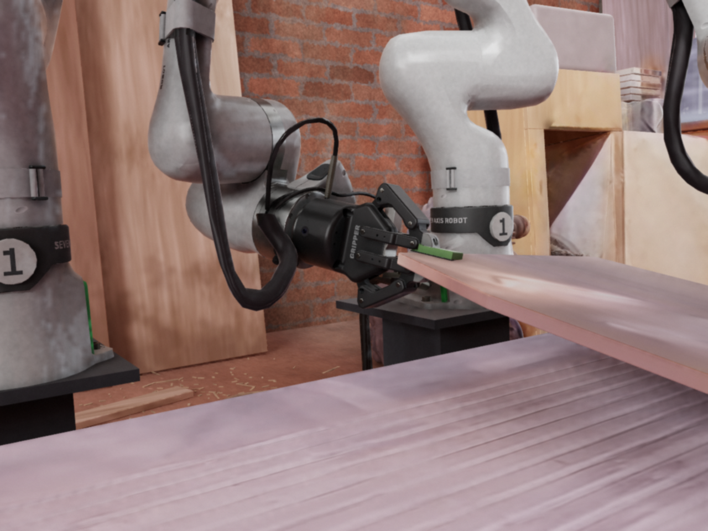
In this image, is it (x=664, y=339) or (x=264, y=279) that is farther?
(x=264, y=279)

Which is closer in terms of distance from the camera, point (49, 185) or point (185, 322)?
point (49, 185)

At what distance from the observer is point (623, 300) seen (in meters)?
0.545

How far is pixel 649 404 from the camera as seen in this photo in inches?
21.05

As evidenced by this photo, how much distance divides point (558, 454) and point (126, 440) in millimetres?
310

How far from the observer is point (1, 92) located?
0.552 metres

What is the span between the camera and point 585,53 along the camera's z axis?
6.867 ft

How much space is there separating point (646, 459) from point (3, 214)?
1.799ft

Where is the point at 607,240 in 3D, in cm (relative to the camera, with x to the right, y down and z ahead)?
(83.5, -8.1, 217.2)

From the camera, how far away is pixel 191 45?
63.2 centimetres

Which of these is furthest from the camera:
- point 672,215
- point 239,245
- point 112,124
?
point 672,215

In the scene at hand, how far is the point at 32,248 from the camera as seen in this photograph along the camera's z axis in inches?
23.42

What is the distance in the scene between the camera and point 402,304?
0.971 m

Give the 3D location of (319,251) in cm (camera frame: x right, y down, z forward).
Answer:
(-3.6, -1.5, 68.2)

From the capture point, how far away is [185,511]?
1.230 feet

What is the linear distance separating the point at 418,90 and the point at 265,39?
1591mm

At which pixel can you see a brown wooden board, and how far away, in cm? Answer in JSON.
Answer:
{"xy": [556, 305], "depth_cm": 48.7}

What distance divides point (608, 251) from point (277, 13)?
1.407 metres
